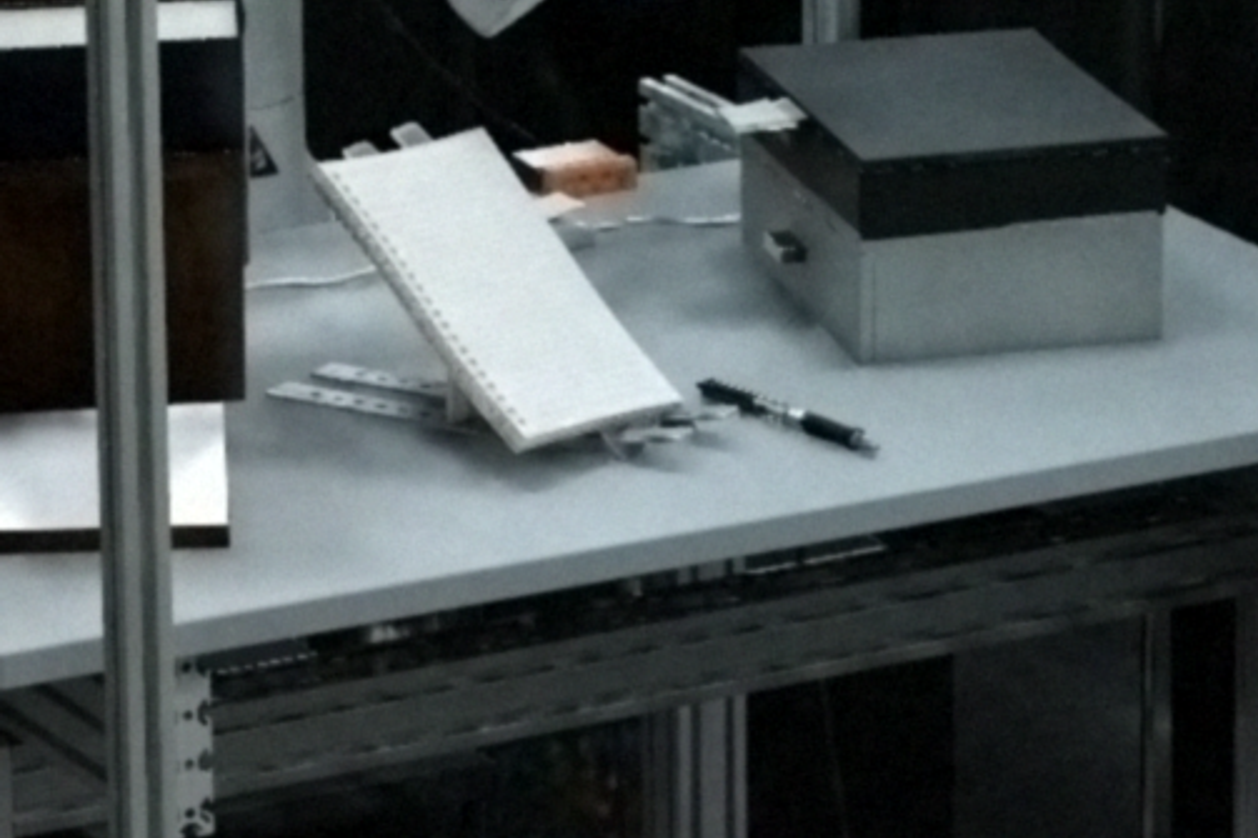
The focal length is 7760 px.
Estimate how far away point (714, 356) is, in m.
4.209
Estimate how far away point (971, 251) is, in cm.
419.1
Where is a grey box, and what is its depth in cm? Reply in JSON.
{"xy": [884, 203], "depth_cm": 416.8}
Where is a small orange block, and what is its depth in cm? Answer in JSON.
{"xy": [611, 171], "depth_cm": 452.4}
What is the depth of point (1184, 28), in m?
4.635
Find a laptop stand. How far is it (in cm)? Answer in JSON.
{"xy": [448, 393], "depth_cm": 407.4}
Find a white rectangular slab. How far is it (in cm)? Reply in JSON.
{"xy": [421, 201], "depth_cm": 405.4}
